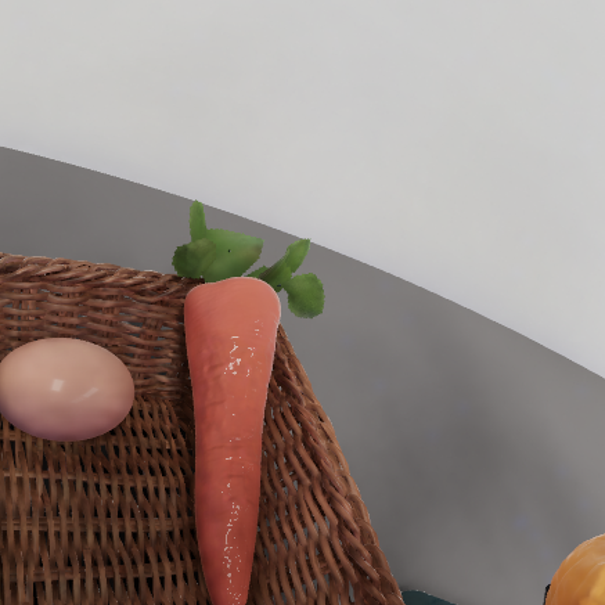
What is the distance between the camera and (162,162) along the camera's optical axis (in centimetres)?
44.9

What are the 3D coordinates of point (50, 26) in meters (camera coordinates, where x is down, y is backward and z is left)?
(-0.215, -0.368, 0.173)

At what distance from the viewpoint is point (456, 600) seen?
0.914ft

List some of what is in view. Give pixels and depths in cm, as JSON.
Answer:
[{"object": "carrot", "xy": [248, 321], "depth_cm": 23.1}, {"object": "pink egg", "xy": [56, 373], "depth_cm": 19.9}]

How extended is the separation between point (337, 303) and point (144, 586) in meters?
0.290

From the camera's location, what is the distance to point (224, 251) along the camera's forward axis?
0.270 meters

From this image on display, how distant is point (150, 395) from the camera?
0.268 metres

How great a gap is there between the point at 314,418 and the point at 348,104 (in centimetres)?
29.1

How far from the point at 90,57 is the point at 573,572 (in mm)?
430

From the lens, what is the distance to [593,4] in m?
0.399

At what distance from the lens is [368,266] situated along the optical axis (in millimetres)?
526

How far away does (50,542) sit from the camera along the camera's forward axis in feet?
0.601

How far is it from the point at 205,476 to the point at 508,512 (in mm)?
247

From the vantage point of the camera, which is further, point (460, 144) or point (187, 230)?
point (460, 144)

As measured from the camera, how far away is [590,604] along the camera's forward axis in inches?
3.50

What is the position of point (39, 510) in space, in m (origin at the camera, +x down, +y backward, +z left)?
(0.081, -0.195, 0.101)
